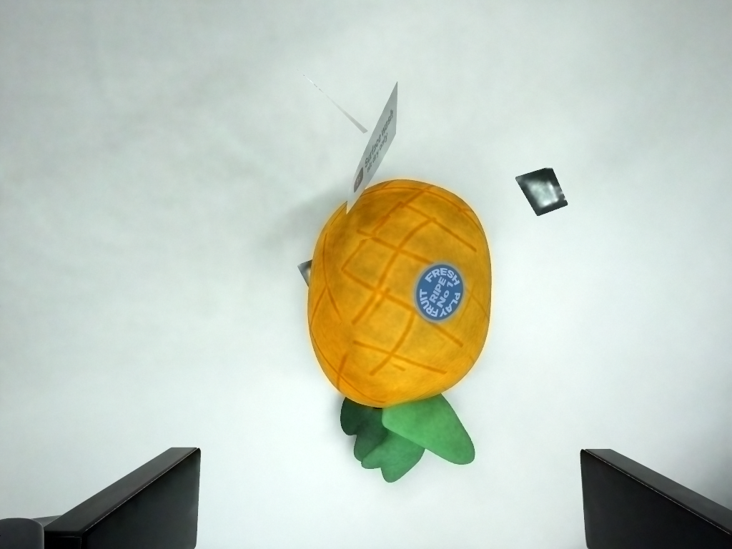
From the tips of the fingers, how far forward along the approach axis is the orange pineapple plush, in m? Number only.
0.030
If the gripper moves 0.2 m in the direction it points, is it still short of the spot at pixel x=75, y=481, or not? True or false?
false
In your own frame, how far and which ways do you need to move to touch the spot at pixel x=519, y=126, in m? Number only. Positive means right and up and forward.
(0.083, 0.150, 0.106)
L/R offset to the orange pineapple plush from the tips, in m? Number only. Count right as positive.
0.006
Quick one: fingertip distance to the spot at pixel x=38, y=465, in m? Number only.
0.224
how do i move the hand so it points straight at the spot at pixel x=75, y=481, left/right and up/down
I need it in m. Number only. Count right and up as positive.
(-0.165, -0.049)
